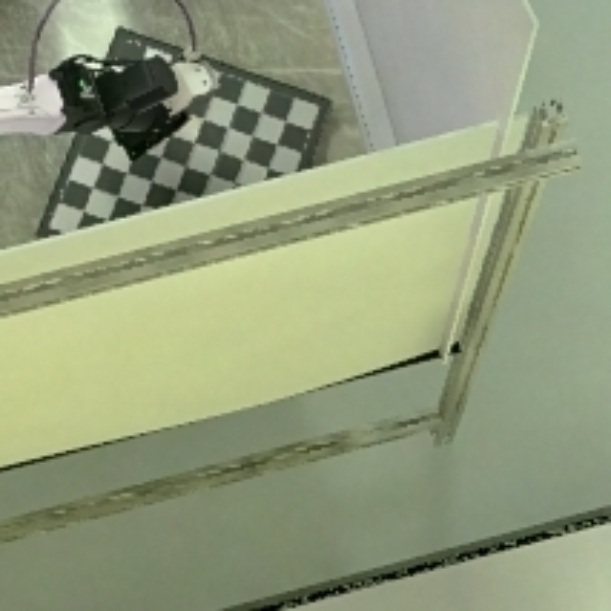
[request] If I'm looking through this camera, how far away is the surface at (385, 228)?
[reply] Approximately 3.70 m.
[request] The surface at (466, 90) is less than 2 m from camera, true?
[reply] No.
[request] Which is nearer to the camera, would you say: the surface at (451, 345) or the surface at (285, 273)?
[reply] The surface at (285, 273) sits closer.
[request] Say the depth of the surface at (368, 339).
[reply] 4.17 m or so.
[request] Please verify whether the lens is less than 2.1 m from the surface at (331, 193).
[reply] No.
